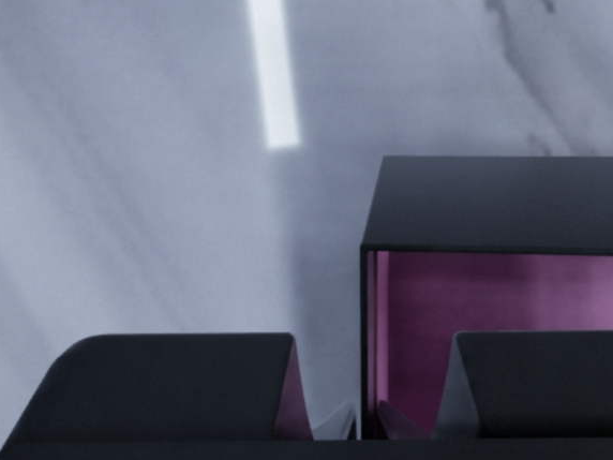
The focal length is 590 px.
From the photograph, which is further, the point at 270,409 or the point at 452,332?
the point at 452,332

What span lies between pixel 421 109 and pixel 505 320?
0.079m

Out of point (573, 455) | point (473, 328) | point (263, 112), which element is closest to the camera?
point (573, 455)

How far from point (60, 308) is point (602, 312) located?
0.192m

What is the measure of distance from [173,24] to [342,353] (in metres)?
0.137

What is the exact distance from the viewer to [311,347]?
0.232m

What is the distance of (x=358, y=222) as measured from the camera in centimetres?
22.0

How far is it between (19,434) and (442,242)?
8.1cm

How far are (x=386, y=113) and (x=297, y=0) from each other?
0.051 metres

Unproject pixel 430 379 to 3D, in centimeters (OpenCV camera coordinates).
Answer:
(4.2, 4.9, 19.8)

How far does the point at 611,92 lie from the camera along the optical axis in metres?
0.204

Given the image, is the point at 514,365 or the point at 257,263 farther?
the point at 257,263

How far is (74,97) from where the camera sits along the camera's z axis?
214 millimetres

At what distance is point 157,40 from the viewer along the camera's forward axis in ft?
0.682

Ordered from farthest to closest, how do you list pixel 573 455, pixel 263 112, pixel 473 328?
pixel 263 112, pixel 473 328, pixel 573 455

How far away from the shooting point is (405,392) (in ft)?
0.661

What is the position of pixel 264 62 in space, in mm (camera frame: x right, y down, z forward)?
(-15, -60, 208)

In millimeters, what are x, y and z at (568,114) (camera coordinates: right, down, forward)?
(97, -43, 207)

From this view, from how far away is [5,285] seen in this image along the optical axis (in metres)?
0.232

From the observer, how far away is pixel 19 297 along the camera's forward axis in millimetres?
233

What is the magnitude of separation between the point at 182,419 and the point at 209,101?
0.591 ft

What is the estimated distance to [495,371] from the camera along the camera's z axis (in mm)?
46
